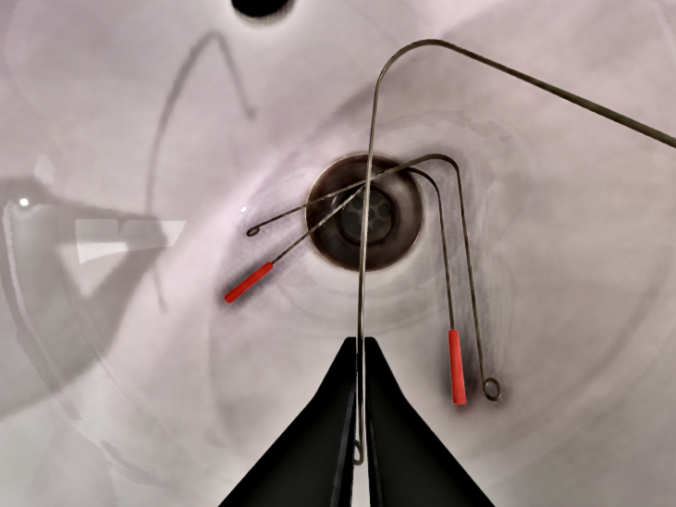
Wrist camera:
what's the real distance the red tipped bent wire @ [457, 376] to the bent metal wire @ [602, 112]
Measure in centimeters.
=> 11.6 centimeters
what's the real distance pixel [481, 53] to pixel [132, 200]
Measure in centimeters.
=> 18.3 centimeters
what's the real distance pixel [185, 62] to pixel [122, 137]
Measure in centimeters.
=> 4.3 centimeters
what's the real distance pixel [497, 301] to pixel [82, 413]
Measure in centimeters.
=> 19.5 centimeters
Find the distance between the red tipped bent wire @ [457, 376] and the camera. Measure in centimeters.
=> 14.8 centimeters
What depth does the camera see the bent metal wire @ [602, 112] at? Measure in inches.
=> 2.8 inches
